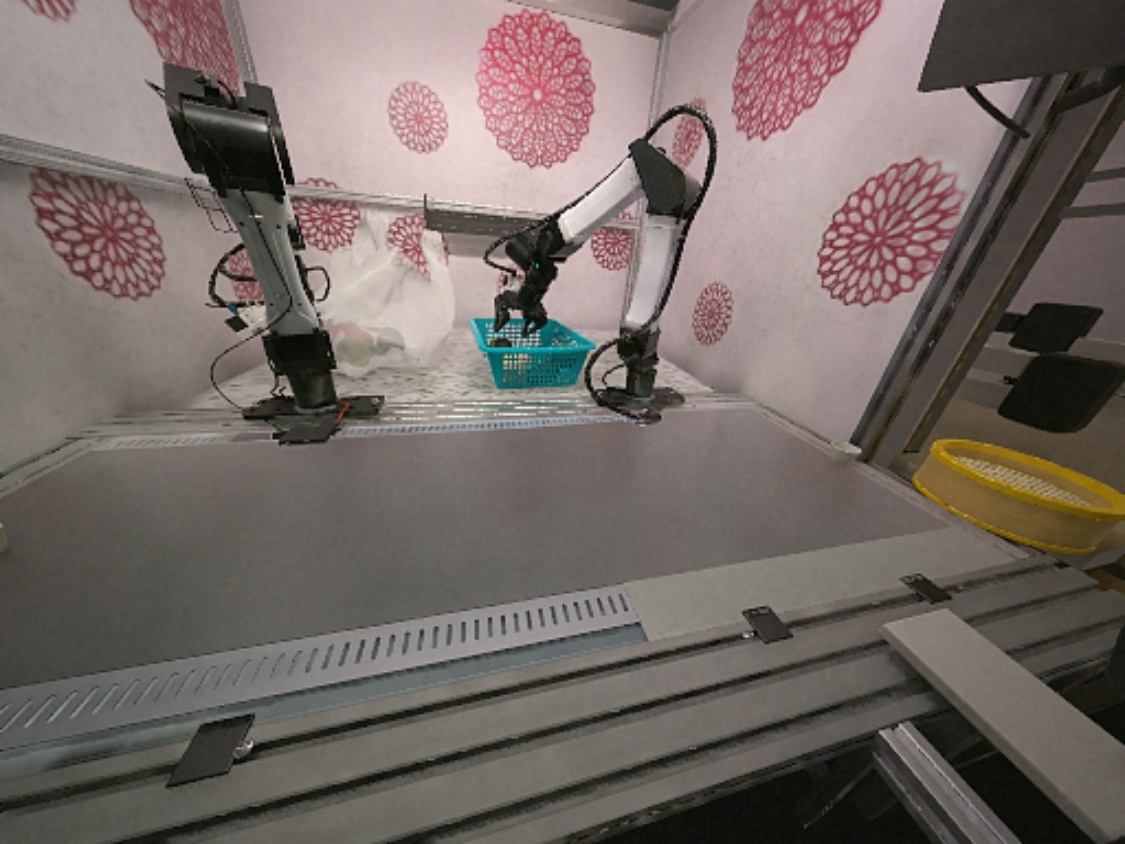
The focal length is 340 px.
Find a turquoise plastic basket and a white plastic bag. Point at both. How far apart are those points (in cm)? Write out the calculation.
Turquoise plastic basket: pixel (495, 365), depth ≈ 72.0 cm
White plastic bag: pixel (381, 295), depth ≈ 74.7 cm
Offset in the image plane ≈ 30.3 cm
Depth offset = 74.7 - 72.0 = 2.7 cm
Straight-line distance = sqrt(offset in the image plane^2 + depth offset^2) = sqrt(30.3^2 + 2.7^2) = 30.4 cm
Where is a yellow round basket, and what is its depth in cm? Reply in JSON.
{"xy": [1057, 515], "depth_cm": 39.6}
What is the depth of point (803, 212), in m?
0.683
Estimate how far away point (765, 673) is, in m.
0.275
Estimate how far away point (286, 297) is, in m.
0.477
